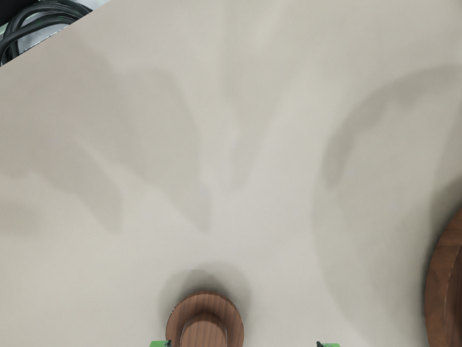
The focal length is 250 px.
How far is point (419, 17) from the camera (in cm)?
15.0
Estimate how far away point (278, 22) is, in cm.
15.0
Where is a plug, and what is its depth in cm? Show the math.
Location: (195, 340)
Edge pixels: (165, 333), (243, 333)
Span in the image = 243 - 165 = 78 px
Actual span ~ 3.9 cm
Depth = focal length * actual span / span in the image = 250 * 3.9 / 78 = 12.5 cm
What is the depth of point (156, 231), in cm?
14.1
